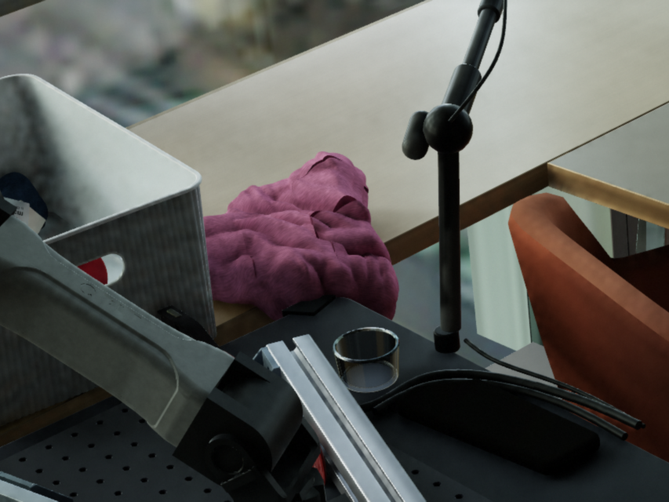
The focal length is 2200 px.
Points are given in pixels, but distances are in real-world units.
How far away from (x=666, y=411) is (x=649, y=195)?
0.308 metres

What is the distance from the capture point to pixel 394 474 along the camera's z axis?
1649 mm

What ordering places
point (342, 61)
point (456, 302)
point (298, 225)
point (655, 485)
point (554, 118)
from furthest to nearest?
1. point (342, 61)
2. point (554, 118)
3. point (298, 225)
4. point (456, 302)
5. point (655, 485)

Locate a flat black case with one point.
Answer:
(531,438)

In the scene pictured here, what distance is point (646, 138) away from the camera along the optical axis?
2.286m

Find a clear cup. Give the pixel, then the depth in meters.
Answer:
[364, 354], 1.896 meters

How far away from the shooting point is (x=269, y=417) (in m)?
1.559

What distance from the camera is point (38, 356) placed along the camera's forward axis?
189.6cm

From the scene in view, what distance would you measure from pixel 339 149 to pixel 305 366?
56.0 cm

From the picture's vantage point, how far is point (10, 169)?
2.239 metres

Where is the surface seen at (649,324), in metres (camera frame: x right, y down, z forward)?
(0.270, 0.063, 1.884)

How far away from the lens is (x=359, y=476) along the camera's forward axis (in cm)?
165.2

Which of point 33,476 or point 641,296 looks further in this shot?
point 641,296

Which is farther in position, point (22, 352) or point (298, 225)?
point (298, 225)

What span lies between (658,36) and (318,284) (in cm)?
70.7

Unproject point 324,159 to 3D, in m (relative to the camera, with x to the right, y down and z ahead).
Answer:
(-0.010, -0.089, 2.137)

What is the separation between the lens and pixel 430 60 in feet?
8.356

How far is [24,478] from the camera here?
69.89 inches

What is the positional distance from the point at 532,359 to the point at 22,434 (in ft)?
5.067
